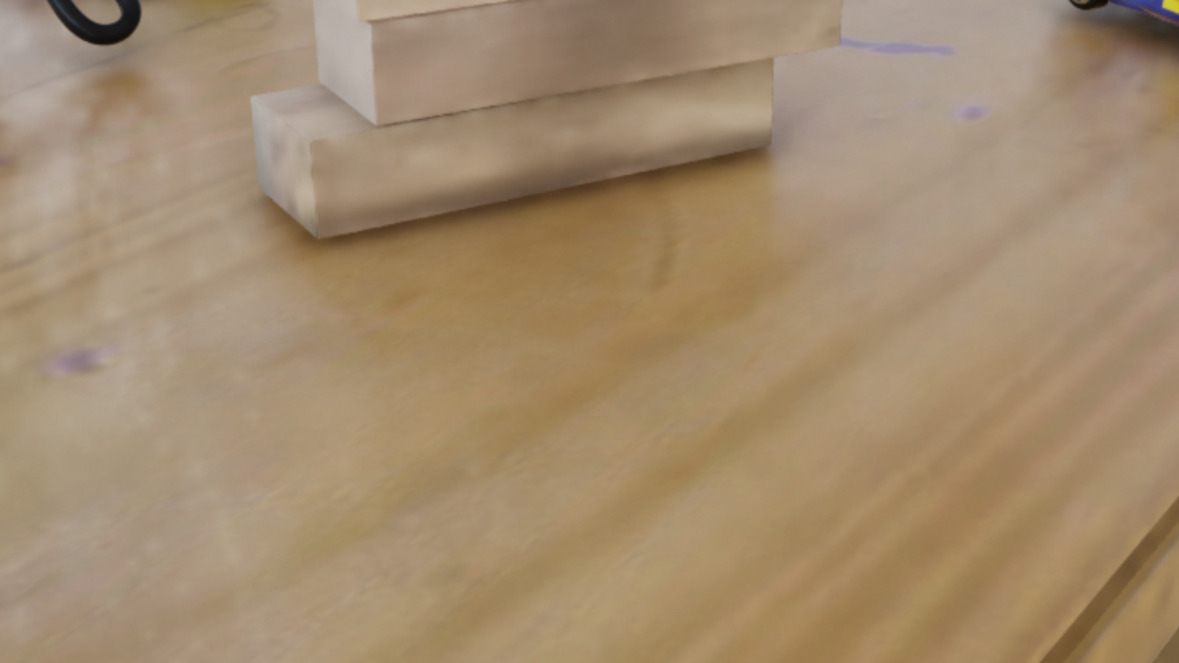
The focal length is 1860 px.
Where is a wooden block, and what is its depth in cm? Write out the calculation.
Position in the image: (559, 149)
Opposite edges: (257, 167), (771, 120)
Apparent size = √((771 − 257)² + (167 − 120)²) = 516 px
Physical size ≈ 7.9 cm
Distance from the camera = focal length × physical size ÷ apparent size = 1860 × 7.9 ÷ 516 = 28.5 cm
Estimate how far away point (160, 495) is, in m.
0.20
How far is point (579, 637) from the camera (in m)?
0.17
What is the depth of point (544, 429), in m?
0.21
